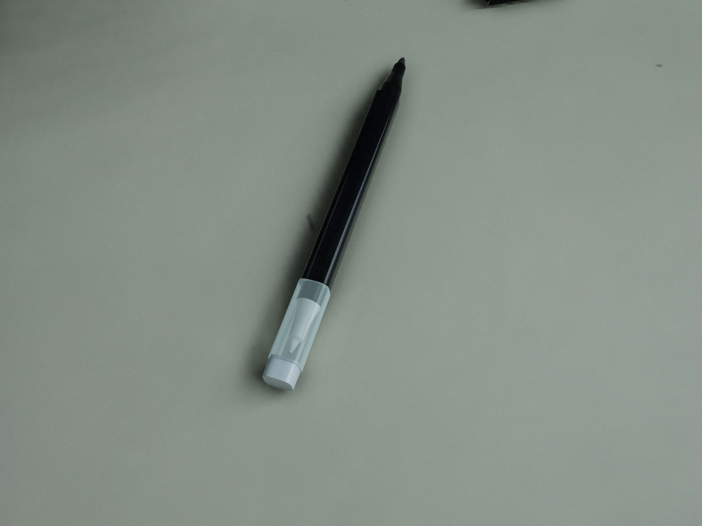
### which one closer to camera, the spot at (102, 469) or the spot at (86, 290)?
the spot at (102, 469)

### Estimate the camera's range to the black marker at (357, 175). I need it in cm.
approximately 19.9 cm

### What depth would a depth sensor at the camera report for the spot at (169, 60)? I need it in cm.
approximately 24.9 cm

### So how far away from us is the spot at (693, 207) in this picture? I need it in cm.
approximately 19.7 cm

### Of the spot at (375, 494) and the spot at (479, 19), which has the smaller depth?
the spot at (375, 494)

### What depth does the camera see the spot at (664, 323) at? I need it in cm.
approximately 17.8 cm

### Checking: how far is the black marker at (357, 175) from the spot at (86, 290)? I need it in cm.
approximately 10.1 cm

